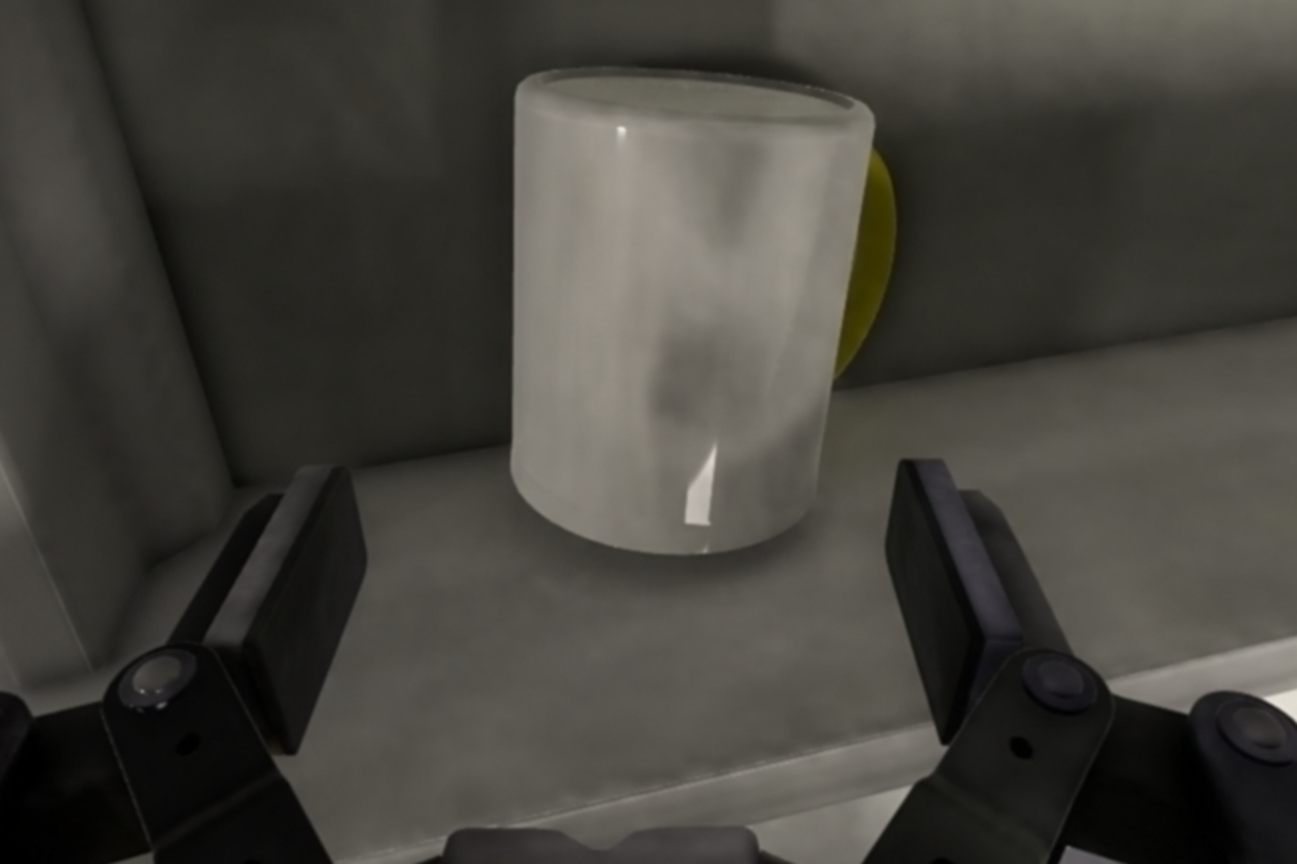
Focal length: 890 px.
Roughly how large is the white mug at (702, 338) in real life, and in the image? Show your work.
Physical size ≈ 11.6 cm
Opposite edges: (701, 553), (705, 73)
Apparent size = √((705 − 701)² + (553 − 73)²) = 480 px
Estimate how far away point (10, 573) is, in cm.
18.3
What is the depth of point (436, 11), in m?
0.221
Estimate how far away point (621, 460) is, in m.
0.196
